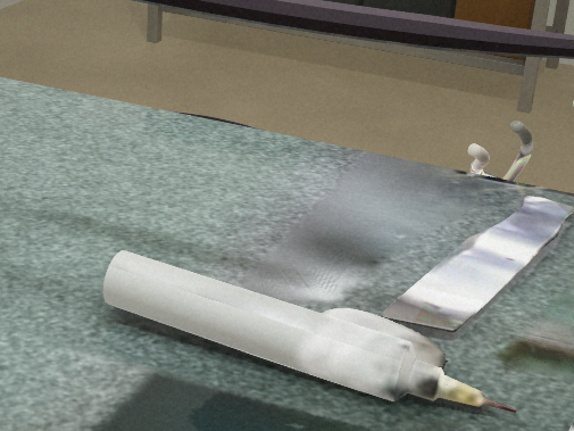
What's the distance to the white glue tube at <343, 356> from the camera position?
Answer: Close to 29.9 cm.
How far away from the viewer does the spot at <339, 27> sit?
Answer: I'd say 29.8 cm.
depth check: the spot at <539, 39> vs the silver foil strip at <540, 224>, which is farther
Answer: The silver foil strip at <540, 224> is the more distant one.
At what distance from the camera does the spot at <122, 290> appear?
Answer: Maybe 31.9 cm.
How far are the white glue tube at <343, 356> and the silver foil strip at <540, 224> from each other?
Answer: Estimated: 12.4 cm.
